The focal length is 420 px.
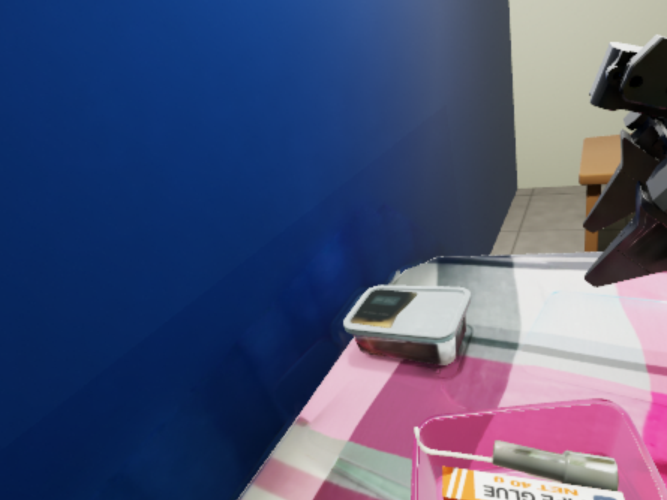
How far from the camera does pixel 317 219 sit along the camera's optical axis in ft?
2.05

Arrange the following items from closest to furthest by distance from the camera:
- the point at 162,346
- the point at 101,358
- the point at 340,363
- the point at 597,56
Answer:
the point at 101,358, the point at 162,346, the point at 340,363, the point at 597,56

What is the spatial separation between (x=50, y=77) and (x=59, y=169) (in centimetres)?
6.6

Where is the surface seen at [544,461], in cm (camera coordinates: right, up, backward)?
(17.6, -17.5, -32.2)

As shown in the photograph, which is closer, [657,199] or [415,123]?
[657,199]

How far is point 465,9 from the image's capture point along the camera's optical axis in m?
1.25

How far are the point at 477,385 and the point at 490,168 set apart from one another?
50.05 inches

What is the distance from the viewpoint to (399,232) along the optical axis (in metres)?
0.87

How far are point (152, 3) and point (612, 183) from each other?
42.2 cm

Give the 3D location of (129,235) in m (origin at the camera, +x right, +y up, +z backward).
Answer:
(-0.172, 0.011, -0.391)

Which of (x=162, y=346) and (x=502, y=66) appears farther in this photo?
(x=502, y=66)

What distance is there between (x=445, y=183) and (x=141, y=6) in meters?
0.86

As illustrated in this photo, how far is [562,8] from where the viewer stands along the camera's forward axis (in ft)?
5.63

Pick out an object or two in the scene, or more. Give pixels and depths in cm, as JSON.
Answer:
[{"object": "clear lidded tub", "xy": [423, 349], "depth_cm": 53.4}]

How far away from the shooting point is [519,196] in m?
2.04

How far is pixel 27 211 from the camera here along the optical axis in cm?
32.9

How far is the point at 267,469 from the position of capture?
1.553ft

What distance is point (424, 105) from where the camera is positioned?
0.98 meters
